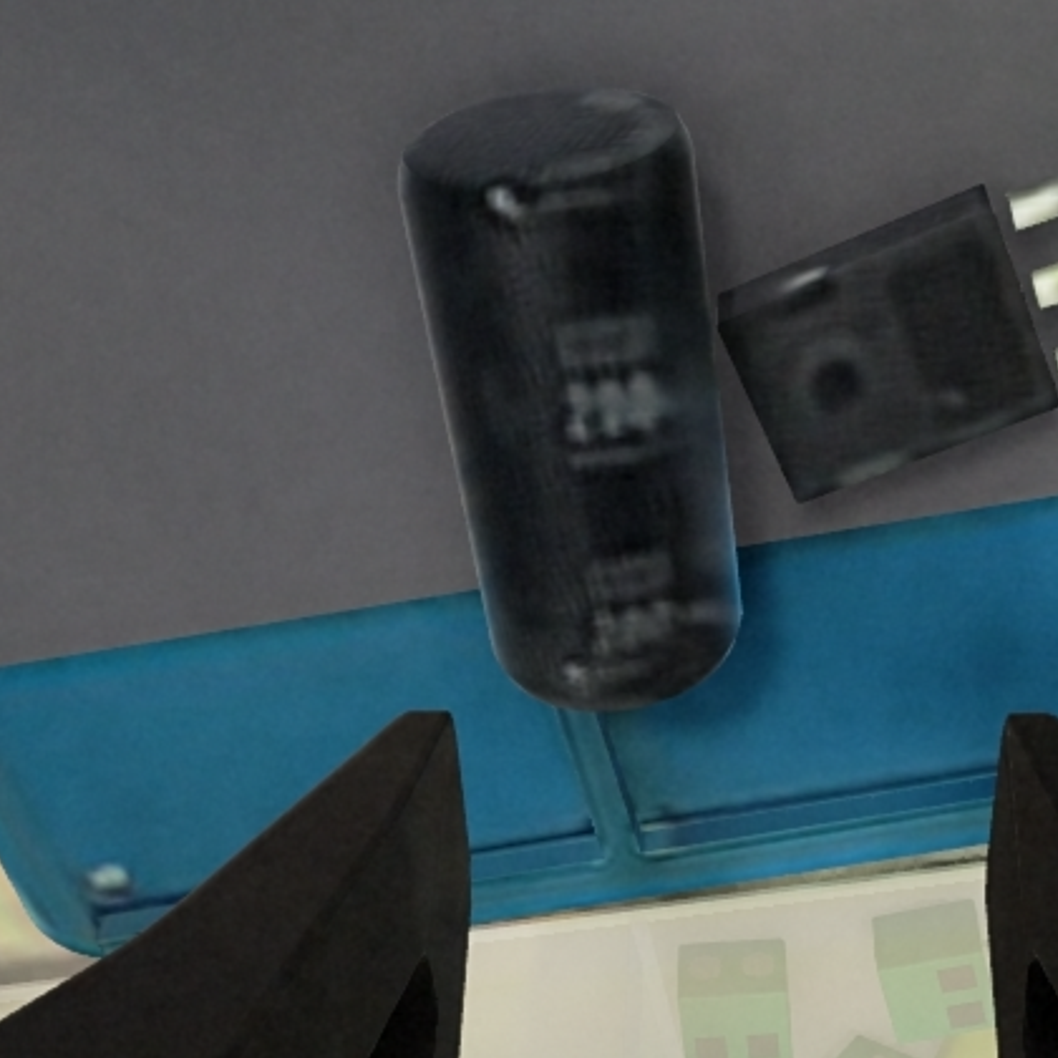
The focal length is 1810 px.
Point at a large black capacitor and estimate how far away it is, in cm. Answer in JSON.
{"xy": [545, 396], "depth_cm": 11.6}
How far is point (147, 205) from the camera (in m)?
0.129
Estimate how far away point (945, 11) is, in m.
0.121
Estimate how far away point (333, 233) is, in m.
0.131
